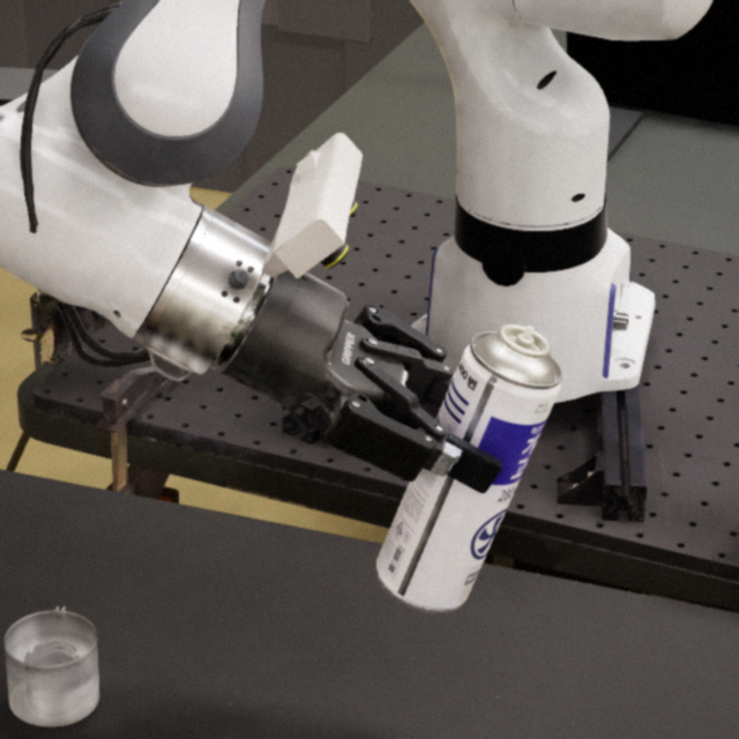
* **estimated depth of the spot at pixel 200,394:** 1.86m.
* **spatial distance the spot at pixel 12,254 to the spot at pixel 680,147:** 1.10m.
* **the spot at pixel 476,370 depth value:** 1.38m.
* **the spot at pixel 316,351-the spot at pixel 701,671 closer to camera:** The spot at pixel 316,351.
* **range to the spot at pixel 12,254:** 1.35m.
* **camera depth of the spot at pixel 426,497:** 1.42m.
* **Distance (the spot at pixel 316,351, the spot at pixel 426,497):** 0.12m.
